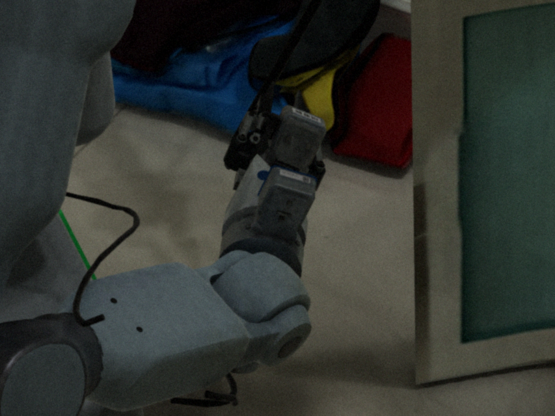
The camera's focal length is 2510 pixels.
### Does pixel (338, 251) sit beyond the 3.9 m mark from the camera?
no

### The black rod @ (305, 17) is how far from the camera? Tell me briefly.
The camera is separated from the black rod @ (305, 17) by 2.41 m.

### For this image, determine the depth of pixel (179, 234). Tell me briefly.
Pixel (179, 234) is at a depth of 2.74 m.

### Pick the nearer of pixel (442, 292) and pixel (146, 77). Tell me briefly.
Of pixel (442, 292) and pixel (146, 77), the shallower in depth is pixel (442, 292).

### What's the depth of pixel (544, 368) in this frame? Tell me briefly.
Pixel (544, 368) has a depth from the camera of 2.56 m.

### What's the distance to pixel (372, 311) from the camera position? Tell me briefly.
From the lens, pixel (372, 311) is about 2.64 m away.

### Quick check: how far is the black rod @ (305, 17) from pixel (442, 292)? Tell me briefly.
The Euclidean distance from the black rod @ (305, 17) to pixel (442, 292) measures 0.30 m.

